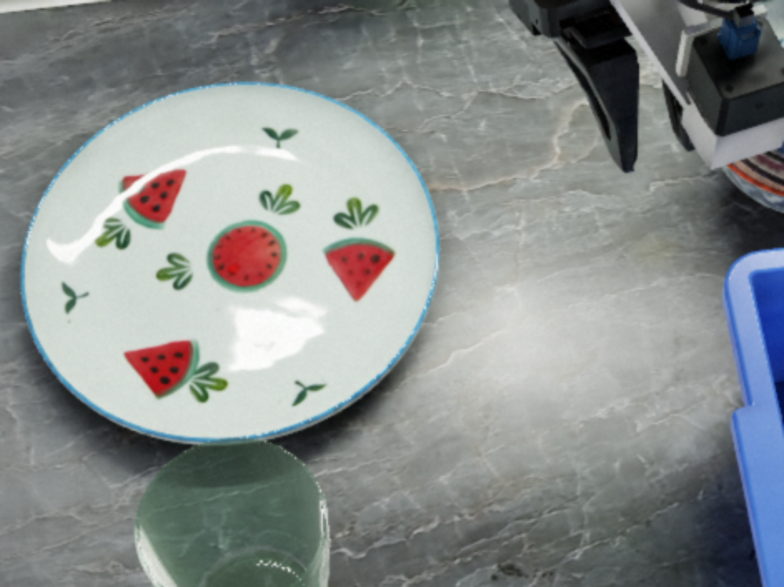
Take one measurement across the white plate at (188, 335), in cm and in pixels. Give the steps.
Physical size ≈ 20.7 cm
Edges: (20, 273), (439, 251)
Apparent size = √((439 − 20)² + (273 − 251)²) = 420 px
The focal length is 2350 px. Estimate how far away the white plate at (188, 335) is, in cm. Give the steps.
Depth = focal length × physical size / apparent size = 2350 × 20.7 / 420 = 115.8 cm
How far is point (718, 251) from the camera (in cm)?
114.6
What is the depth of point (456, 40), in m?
1.225
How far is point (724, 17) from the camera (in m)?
0.842
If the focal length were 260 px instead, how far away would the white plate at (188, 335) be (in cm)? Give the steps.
Depth = focal length × physical size / apparent size = 260 × 20.7 / 420 = 12.8 cm
